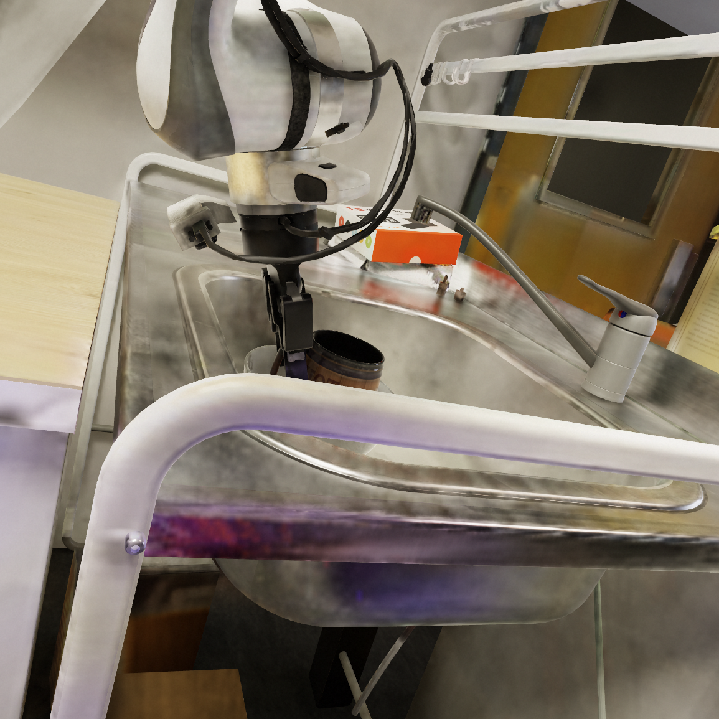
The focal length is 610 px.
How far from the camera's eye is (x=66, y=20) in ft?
0.06

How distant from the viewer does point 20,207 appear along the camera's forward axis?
65.0cm

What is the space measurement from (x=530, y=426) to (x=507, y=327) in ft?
2.02

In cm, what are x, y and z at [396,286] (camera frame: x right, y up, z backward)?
(5.7, 11.3, -93.3)

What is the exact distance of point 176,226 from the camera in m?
0.49

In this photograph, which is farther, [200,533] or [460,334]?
[460,334]

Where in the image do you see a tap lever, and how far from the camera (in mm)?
(632, 309), 609 mm

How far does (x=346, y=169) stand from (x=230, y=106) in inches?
6.38

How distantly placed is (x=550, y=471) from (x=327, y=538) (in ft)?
1.24

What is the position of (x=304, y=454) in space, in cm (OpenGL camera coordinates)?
(-2.9, -5.0, -31.9)

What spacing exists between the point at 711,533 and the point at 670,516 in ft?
0.08

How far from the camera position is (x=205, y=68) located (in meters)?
0.38

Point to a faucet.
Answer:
(587,353)

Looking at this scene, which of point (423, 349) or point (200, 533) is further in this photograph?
point (423, 349)

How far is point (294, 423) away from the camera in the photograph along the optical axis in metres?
0.24

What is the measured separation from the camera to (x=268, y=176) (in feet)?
1.72

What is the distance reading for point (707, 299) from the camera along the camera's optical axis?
2.414 ft

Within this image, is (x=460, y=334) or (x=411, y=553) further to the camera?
(x=460, y=334)

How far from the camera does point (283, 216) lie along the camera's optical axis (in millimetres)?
546
